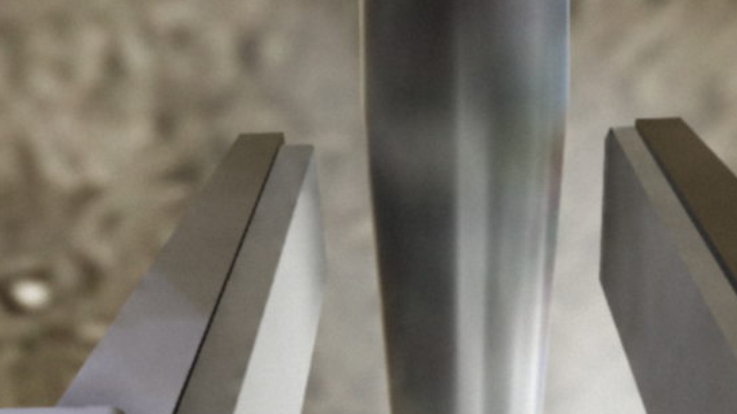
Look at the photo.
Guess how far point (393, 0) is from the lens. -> 0.059 m.
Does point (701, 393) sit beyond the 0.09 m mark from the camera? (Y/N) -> N.
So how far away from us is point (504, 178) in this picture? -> 0.063 m.
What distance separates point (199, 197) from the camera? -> 0.066 m.
